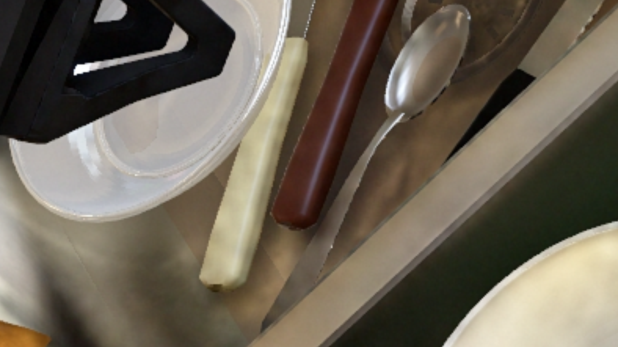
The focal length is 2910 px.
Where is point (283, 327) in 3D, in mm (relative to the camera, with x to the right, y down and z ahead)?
(-7, 41, 779)

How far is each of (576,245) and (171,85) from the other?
171 mm

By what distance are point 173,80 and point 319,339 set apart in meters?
0.112

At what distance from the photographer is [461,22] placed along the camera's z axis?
0.960 m

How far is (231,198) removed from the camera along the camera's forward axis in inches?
38.32

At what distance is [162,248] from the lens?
0.995 metres

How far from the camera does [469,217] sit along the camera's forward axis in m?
0.760

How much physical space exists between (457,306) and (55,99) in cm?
12.6

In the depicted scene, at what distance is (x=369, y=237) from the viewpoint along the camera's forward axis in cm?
77.6

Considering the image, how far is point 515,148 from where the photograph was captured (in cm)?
76.1

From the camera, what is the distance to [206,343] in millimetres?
961

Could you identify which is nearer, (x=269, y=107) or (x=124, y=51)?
(x=124, y=51)

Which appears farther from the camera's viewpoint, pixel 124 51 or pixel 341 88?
pixel 341 88

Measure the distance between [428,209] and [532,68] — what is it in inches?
6.83

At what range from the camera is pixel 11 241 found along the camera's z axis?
0.976 m

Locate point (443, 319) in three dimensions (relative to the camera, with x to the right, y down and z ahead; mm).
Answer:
(36, 39, 776)
